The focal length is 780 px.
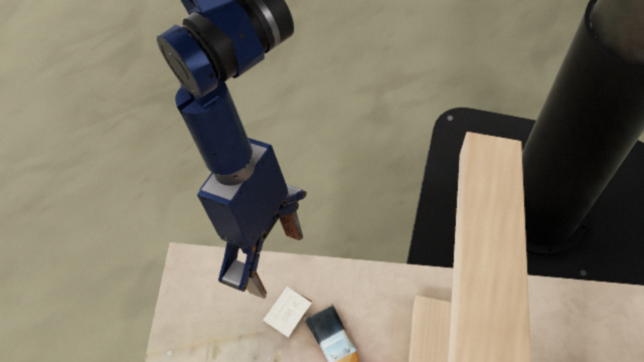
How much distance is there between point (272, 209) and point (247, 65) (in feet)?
0.678

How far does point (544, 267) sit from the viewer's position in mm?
1536

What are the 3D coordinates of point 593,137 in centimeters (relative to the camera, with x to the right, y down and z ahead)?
(41.4, -6.7, 118.8)

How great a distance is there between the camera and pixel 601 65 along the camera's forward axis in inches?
41.85

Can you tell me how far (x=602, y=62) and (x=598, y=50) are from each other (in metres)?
0.018

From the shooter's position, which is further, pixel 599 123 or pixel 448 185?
pixel 448 185

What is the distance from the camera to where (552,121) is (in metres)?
1.237

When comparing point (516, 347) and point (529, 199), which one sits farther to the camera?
point (529, 199)

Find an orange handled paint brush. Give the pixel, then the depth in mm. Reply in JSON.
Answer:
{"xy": [335, 351], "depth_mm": 966}

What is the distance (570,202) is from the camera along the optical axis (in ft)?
4.514

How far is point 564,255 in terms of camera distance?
5.079 feet

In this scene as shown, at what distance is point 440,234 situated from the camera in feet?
5.155

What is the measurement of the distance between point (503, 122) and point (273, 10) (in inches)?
44.45

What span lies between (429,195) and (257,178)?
34.79 inches

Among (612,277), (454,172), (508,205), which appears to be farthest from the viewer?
(454,172)

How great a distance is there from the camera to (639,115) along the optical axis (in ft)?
3.699

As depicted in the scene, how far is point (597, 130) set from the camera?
1170 millimetres

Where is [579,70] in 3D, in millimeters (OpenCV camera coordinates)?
(367, -157, 1112)
